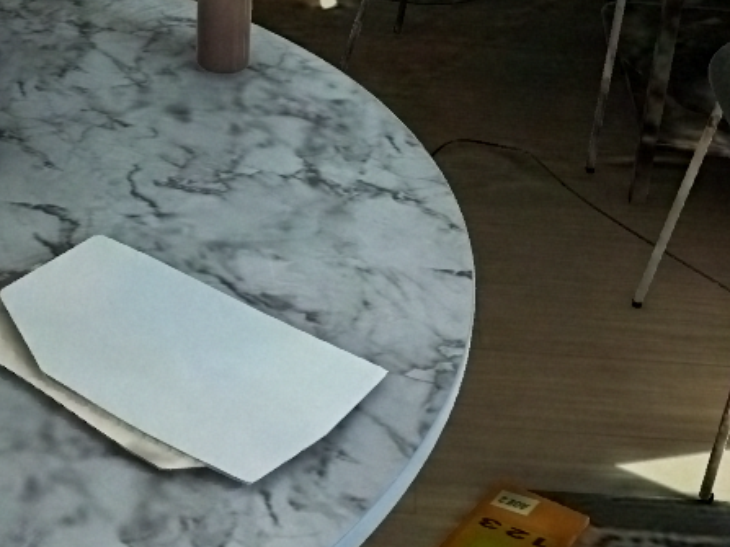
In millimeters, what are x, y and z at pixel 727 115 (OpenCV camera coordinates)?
(478, -209, 2041)

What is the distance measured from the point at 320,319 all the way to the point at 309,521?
0.194 m

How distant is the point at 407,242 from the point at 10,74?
390 mm

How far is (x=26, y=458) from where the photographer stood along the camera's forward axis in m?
0.862

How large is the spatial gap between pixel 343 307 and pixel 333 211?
125 mm

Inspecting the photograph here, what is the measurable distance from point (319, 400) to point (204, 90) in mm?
436

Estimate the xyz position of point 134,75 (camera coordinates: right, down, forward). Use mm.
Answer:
(-189, -162, 1284)

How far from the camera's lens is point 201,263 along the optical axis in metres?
1.045

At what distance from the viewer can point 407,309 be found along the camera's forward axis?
1015 millimetres

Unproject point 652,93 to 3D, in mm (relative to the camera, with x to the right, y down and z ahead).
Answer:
(487, -304, 2622)

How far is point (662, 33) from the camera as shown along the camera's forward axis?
2.564 m

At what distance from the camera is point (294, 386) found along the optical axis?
3.015 feet

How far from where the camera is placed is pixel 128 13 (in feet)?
4.565

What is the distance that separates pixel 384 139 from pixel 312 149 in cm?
6.1

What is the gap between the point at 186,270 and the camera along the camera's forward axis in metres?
1.036

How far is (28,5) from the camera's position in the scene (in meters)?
1.390

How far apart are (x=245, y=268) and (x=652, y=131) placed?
68.12 inches

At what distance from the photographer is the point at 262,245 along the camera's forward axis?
3.510 feet
